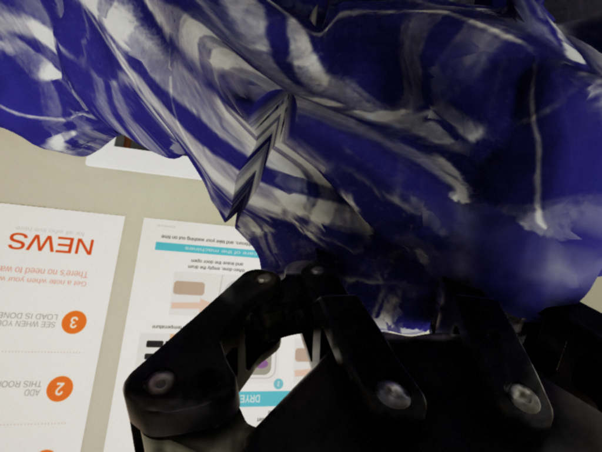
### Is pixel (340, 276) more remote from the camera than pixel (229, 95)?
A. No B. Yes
B.

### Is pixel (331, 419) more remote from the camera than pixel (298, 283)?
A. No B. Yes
A.

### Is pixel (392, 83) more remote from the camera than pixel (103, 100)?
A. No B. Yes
A.

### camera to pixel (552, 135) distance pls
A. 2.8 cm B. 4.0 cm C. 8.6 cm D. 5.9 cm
C.

